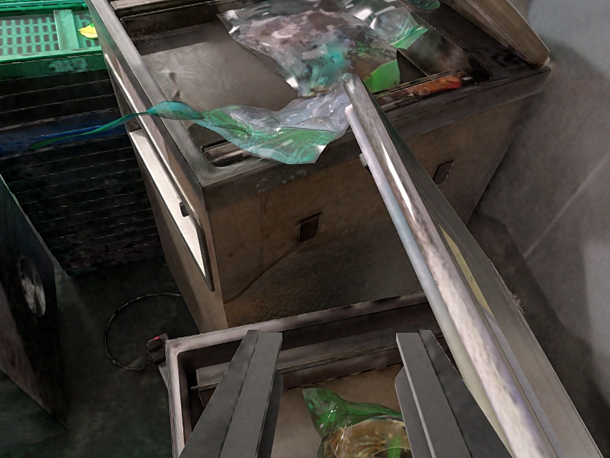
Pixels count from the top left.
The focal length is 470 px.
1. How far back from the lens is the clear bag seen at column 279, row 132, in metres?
~0.542m
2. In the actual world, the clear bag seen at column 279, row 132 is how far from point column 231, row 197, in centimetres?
~9.7cm
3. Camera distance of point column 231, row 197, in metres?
~0.513m
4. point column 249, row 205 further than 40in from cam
no
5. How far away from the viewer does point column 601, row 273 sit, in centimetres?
~65.0cm
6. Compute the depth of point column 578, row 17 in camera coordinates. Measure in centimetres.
~65.2cm
